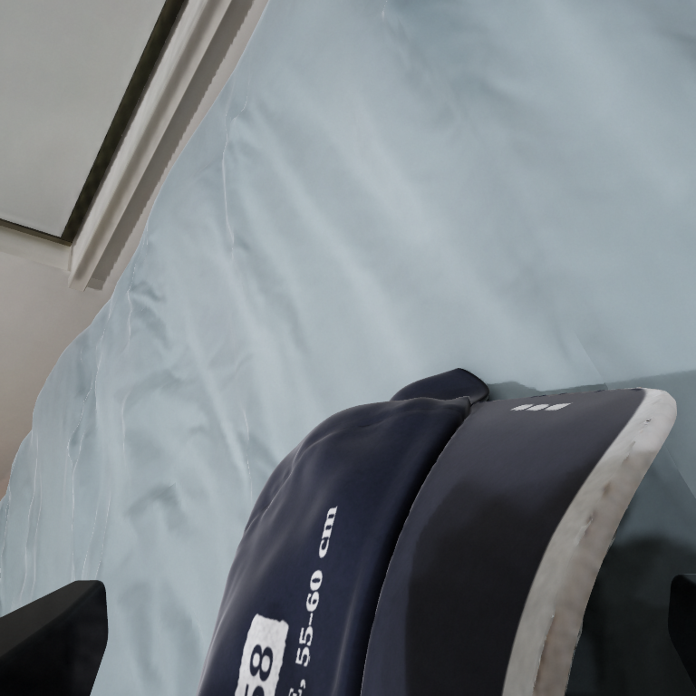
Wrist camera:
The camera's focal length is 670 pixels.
In this image, the depth of the surface at [687, 336] is roughly eighteen centimetres.
Of the surface at [448, 597] and the surface at [631, 615], the one farther from the camera is the surface at [631, 615].
The surface at [223, 94] has a depth from the camera of sixty centimetres.
